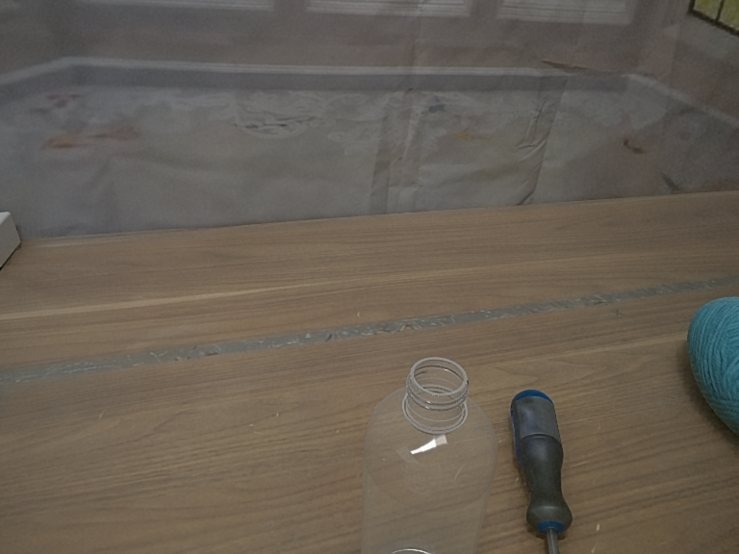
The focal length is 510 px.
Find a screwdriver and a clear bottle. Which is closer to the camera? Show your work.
Screwdriver: pixel (547, 455), depth ≈ 35.8 cm
Clear bottle: pixel (434, 511), depth ≈ 21.6 cm
Comparison: 21.6 < 35.8
Closer to the camera: clear bottle
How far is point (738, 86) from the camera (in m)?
0.800
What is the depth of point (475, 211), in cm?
78.9
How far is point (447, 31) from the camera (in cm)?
63.6
